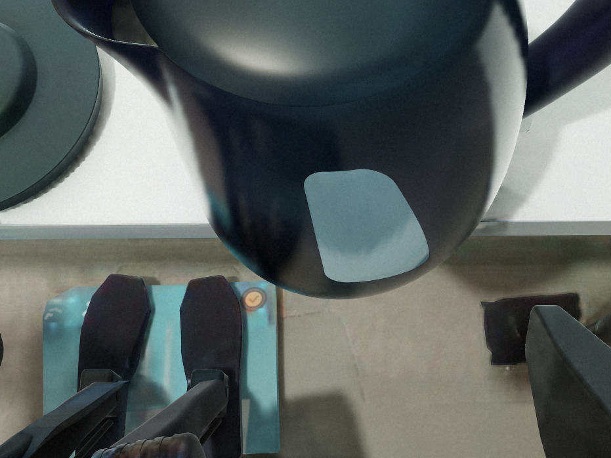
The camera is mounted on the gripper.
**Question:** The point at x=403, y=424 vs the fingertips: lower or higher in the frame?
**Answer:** In the frame, the point at x=403, y=424 appears lower than the fingertips.

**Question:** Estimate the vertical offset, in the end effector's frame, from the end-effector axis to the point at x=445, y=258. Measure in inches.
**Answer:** In the gripper frame, the vertical correction needed to align with the point at x=445, y=258 is 4.9 in down.

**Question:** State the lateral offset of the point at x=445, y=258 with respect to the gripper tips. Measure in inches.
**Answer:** 2.5 in right to line up with the point at x=445, y=258.

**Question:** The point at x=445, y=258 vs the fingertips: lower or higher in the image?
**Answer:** The point at x=445, y=258 is higher in the image.

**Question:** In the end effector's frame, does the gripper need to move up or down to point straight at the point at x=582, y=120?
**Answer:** To aim directly at the point at x=582, y=120, the end effector must shift, in its own frame, down.

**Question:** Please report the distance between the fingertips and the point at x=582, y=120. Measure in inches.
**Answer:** 13.6 in from the fingertips.

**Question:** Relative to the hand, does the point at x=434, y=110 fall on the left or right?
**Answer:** Right, as far as I can tell.

